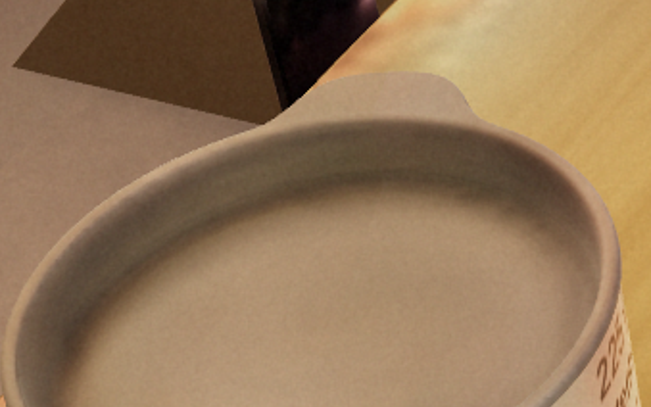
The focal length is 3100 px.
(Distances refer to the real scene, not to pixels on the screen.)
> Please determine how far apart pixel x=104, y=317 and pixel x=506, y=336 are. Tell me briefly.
From pixel x=104, y=317 to pixel x=506, y=336 it is 4.5 centimeters.
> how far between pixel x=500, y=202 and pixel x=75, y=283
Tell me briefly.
distance from pixel x=500, y=202 to pixel x=75, y=283 is roughly 4.6 centimeters
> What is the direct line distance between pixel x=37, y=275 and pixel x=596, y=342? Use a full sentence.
The real-world distance between pixel x=37, y=275 and pixel x=596, y=342 is approximately 6.2 centimeters.
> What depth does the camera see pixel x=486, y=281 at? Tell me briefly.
The image puts pixel x=486, y=281 at a depth of 32.1 centimeters.
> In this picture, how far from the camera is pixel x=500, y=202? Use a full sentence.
The distance between the camera and pixel x=500, y=202 comes out to 33.0 centimeters.
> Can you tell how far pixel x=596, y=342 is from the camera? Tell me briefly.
The image puts pixel x=596, y=342 at a depth of 29.7 centimeters.
